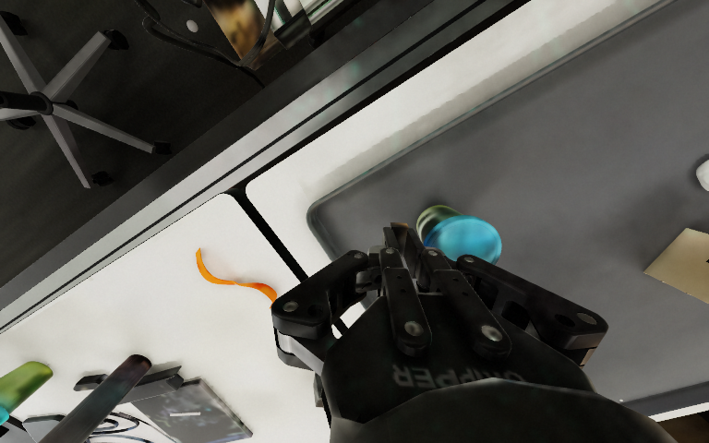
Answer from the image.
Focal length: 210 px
The dark grey cylinder at (126, 378) lies at roughly 365 millimetres from the camera.
The image puts the point at (3, 353) at a depth of 410 millimetres.
Straight-line distance, the point at (293, 346) to the dark grey cylinder at (126, 378): 514 millimetres.
When the point at (293, 346) and the point at (564, 72) are compared by distance to the camera, the closer is the point at (293, 346).
Of the point at (688, 412) and the point at (604, 181), the shallower in depth is the point at (604, 181).
In this image, the depth of the point at (294, 88) is roughly 369 millimetres.
